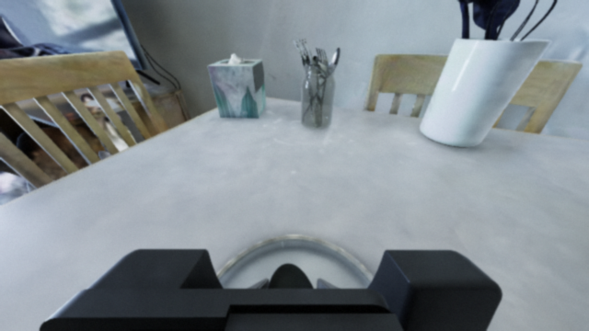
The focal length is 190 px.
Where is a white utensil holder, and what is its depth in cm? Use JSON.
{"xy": [486, 65], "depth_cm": 30.0}
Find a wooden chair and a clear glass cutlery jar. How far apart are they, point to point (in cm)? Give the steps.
Wooden chair: pixel (118, 67), depth ~ 66.3 cm
Clear glass cutlery jar: pixel (311, 109), depth ~ 42.2 cm
Gap across the image ~ 70.3 cm
Depth gap = 66.3 - 42.2 = 24.1 cm
Distance = sqrt(gap across the image**2 + depth gap**2) = sqrt(70.3**2 + 24.1**2) = 74.3 cm
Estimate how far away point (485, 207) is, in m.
0.258
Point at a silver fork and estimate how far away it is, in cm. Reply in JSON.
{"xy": [306, 60], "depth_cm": 40.5}
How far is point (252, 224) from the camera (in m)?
0.236
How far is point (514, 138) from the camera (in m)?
0.418
